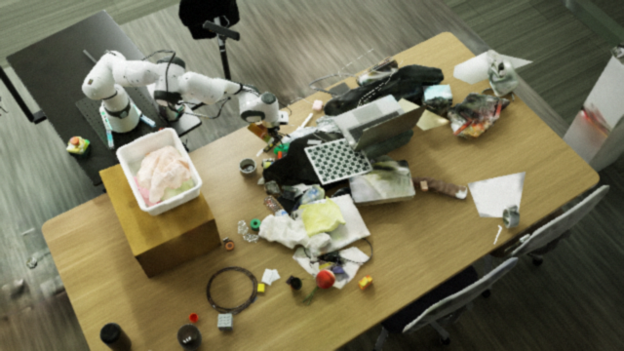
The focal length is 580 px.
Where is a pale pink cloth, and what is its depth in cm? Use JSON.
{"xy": [155, 174], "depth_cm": 243.4}
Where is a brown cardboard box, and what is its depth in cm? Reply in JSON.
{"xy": [159, 248], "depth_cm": 240.1}
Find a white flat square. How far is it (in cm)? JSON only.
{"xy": [349, 214], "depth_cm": 268.8}
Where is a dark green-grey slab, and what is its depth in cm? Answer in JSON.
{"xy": [394, 144], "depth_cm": 287.1}
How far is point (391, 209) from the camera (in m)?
2.764
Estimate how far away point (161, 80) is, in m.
2.459
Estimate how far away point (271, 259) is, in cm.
262.7
